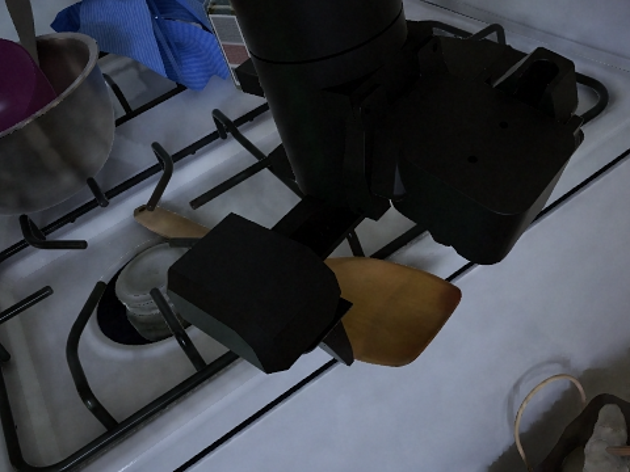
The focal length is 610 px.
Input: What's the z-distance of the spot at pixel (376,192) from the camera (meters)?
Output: 0.22
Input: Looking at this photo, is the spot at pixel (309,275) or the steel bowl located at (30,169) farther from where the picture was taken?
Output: steel bowl located at (30,169)
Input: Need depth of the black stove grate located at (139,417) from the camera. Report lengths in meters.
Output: 0.34
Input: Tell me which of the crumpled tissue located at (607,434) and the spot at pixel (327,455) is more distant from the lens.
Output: crumpled tissue located at (607,434)
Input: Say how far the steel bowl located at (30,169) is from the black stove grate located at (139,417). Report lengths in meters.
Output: 0.21
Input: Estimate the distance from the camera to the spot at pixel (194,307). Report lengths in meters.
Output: 0.22
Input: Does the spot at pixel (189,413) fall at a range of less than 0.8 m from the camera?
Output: Yes.
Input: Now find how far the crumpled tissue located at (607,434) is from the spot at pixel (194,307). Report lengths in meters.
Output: 0.42
